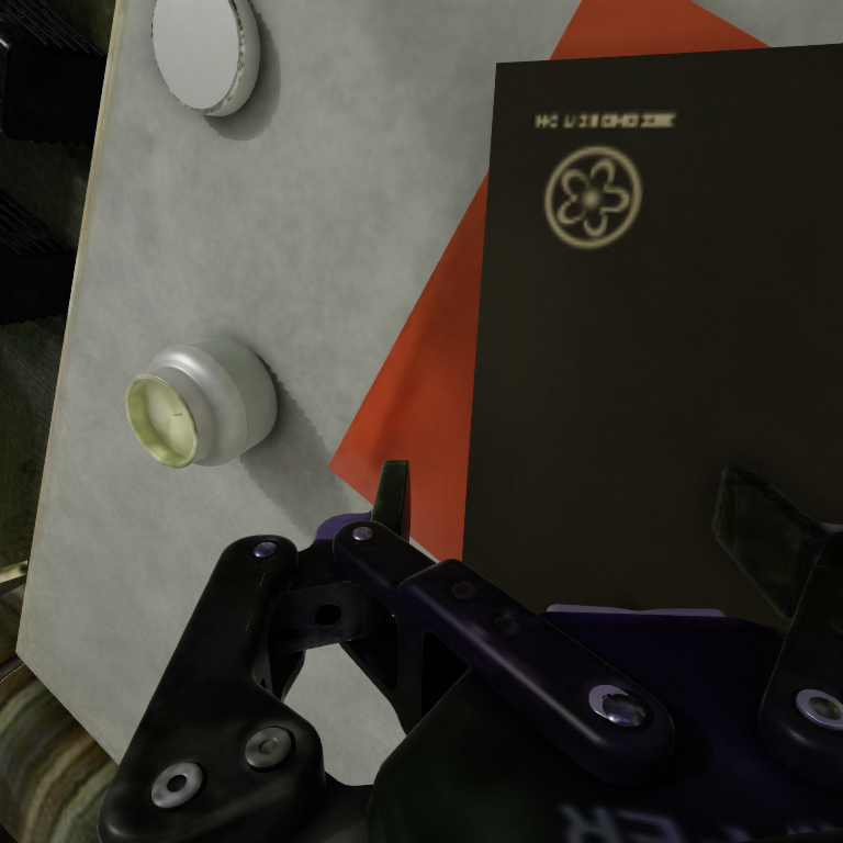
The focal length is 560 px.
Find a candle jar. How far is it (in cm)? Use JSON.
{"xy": [221, 420], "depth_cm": 32.7}
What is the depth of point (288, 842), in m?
0.065
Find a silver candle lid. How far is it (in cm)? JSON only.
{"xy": [194, 47], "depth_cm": 28.4}
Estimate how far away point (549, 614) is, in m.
0.093
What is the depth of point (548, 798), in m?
0.063
